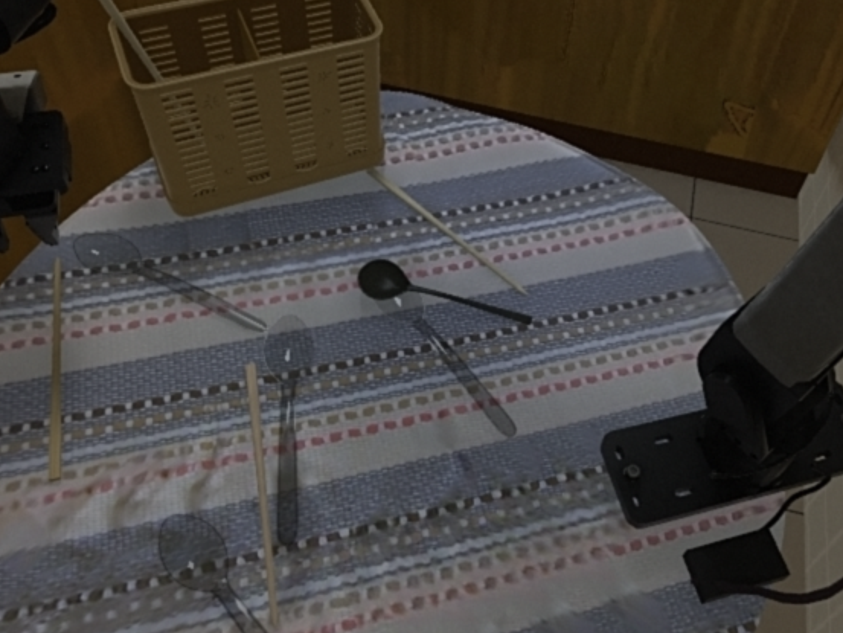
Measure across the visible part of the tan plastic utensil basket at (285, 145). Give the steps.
Real span: about 18.9 cm
Edge pixels: (141, 118), (379, 54)
Span in the image = sqrt((379 - 141)^2 + (118 - 54)^2) = 246 px
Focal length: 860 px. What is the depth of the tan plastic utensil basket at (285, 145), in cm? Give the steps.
Depth = focal length * real span / span in the image = 860 * 18.9 / 246 = 66.1 cm
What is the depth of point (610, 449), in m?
0.613
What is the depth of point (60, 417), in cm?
62.1
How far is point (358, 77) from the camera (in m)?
0.710
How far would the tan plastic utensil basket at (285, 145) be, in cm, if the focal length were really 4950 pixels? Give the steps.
Depth = focal length * real span / span in the image = 4950 * 18.9 / 246 = 380.3 cm
